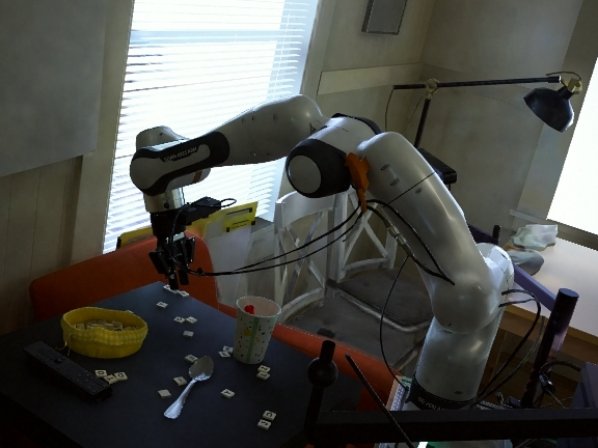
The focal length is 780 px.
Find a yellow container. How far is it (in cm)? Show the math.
Location: (107, 340)
Endpoints: (63, 329), (145, 336)
Apparent size = sqrt((145 - 63)**2 + (336 - 329)**2) = 82 px
Actual size ~ 15.0 cm
Depth = focal length * actual size / apparent size = 780 * 15.0 / 82 = 142.7 cm
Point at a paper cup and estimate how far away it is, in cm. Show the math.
Location: (259, 336)
Endpoints: (255, 363), (259, 296)
Apparent size = sqrt((259 - 255)**2 + (363 - 296)**2) = 67 px
Actual size ~ 13.2 cm
Depth = focal length * actual size / apparent size = 780 * 13.2 / 67 = 153.7 cm
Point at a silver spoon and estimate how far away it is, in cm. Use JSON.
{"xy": [199, 368], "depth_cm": 145.2}
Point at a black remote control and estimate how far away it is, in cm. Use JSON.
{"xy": [44, 354], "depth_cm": 136.0}
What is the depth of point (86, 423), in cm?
124.2
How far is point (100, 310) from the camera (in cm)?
152.0
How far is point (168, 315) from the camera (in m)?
1.644
